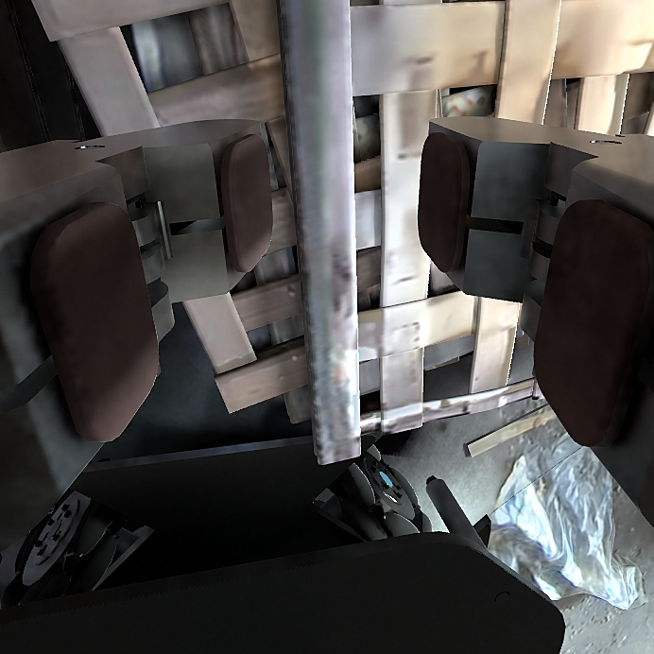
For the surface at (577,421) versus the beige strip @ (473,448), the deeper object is the beige strip @ (473,448).
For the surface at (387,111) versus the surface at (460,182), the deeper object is the surface at (387,111).
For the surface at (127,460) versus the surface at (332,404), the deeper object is the surface at (127,460).
